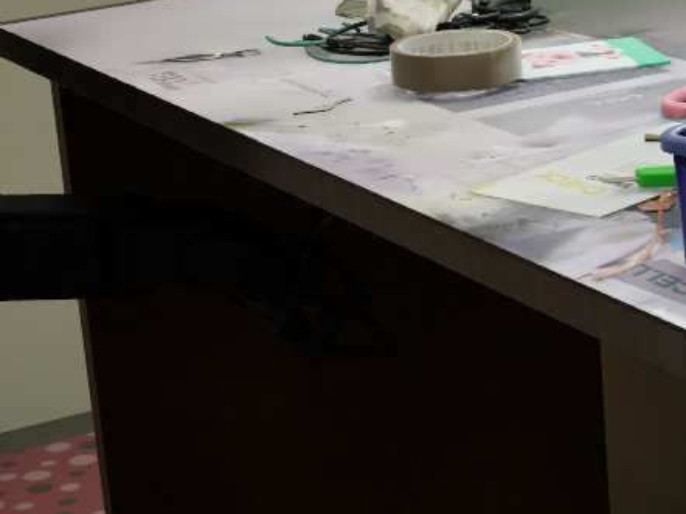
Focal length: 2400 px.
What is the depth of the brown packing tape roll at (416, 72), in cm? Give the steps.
Actual size ≈ 9.2 cm
Opposite edges: (391, 65), (521, 56)
Size in the image = √((521 − 391)² + (65 − 56)²) = 130 px
Distance from the camera = focal length × actual size / size in the image = 2400 × 9.2 / 130 = 169.8 cm
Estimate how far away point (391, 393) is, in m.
2.341
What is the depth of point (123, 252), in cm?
195.3
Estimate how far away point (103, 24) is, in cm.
203.9
